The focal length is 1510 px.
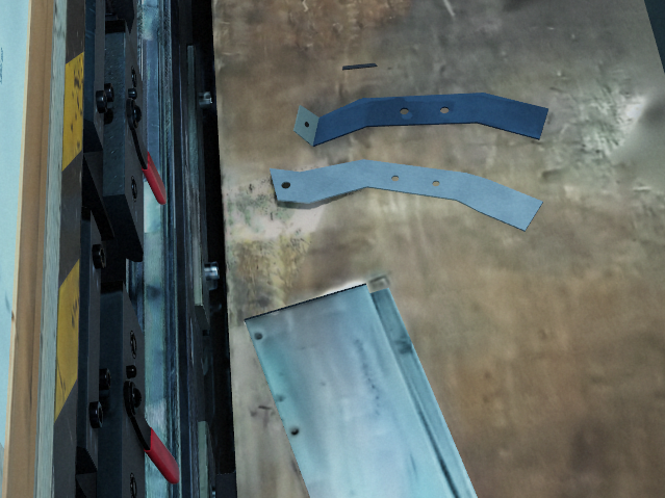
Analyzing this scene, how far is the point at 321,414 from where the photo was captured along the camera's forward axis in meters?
1.18

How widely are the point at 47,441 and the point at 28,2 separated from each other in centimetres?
22.4

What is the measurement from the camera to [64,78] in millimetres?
844

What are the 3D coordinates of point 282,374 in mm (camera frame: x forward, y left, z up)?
(1205, 39, -100)

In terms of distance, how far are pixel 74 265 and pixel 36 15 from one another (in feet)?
0.44

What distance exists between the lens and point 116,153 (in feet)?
3.24

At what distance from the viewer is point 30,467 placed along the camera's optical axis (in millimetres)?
667

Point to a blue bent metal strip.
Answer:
[359,111]

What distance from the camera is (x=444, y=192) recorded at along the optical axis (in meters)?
1.29

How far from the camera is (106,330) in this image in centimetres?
91.1

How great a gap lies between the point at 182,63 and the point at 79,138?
570 millimetres

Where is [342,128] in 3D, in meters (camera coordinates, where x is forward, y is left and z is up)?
(1.342, -0.009, 0.107)

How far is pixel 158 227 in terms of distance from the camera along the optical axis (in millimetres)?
1237

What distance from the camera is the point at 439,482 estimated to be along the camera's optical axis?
1140 mm
